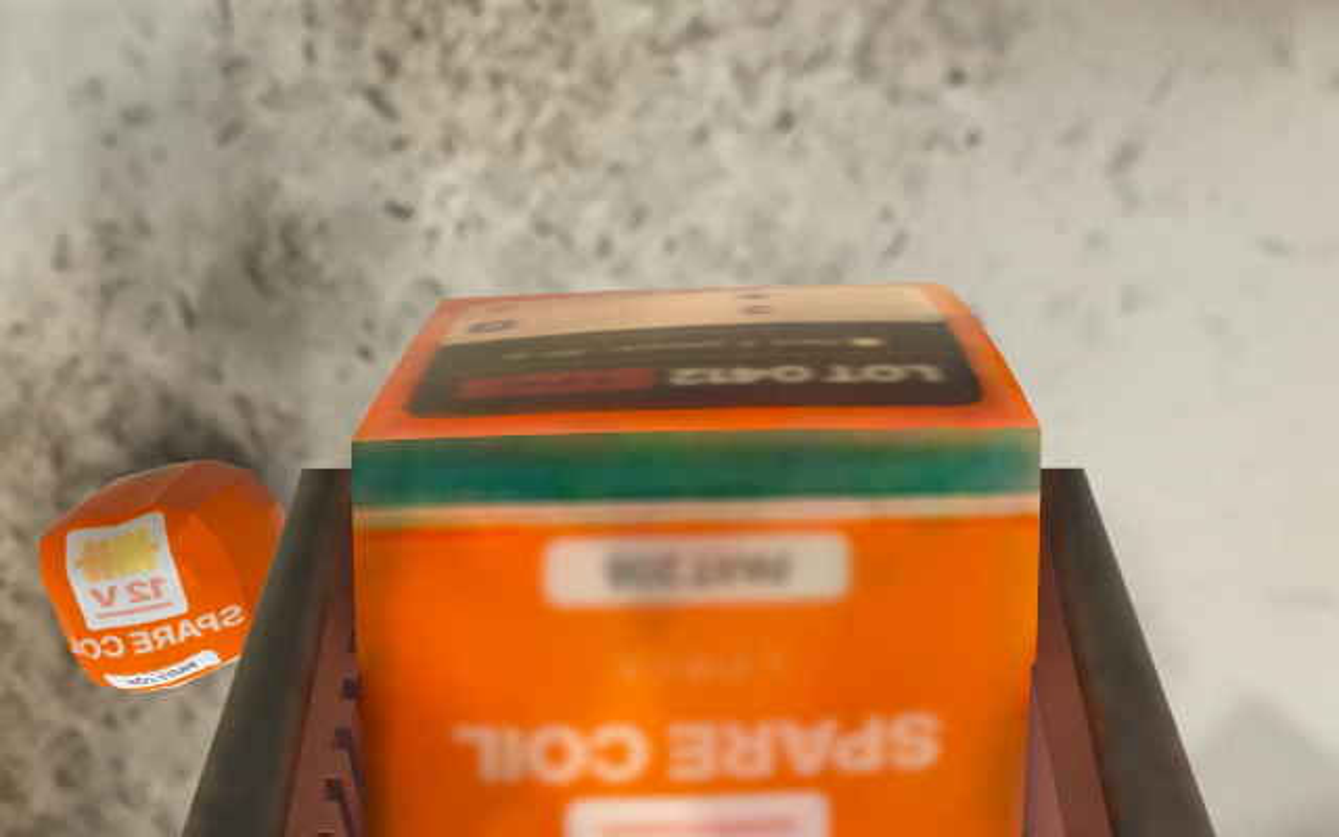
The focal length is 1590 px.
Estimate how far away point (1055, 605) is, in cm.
11.6
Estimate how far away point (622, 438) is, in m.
0.11
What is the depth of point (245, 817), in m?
0.10
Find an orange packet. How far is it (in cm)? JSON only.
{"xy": [122, 591], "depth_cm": 23.4}
